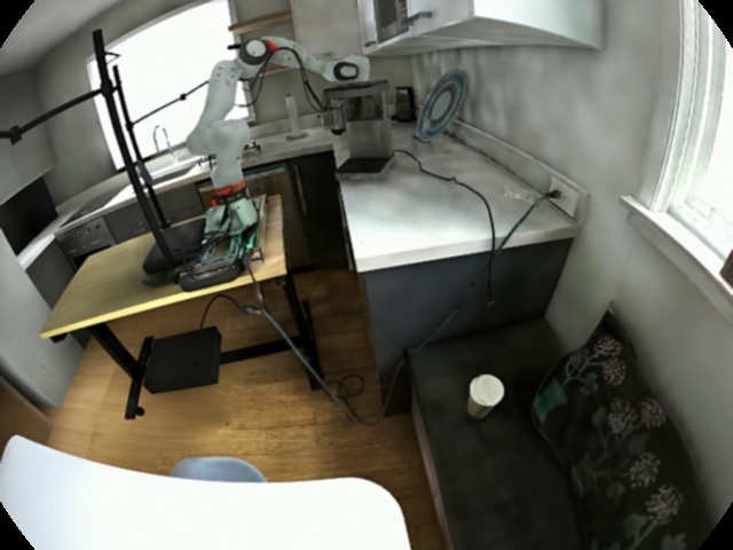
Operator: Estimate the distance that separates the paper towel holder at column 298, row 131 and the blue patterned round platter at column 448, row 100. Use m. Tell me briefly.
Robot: I'd say 1.006 metres.
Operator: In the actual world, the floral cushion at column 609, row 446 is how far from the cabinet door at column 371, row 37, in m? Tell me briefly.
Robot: That's roughly 1.837 metres.
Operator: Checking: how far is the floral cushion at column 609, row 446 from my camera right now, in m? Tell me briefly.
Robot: Its depth is about 0.403 metres.
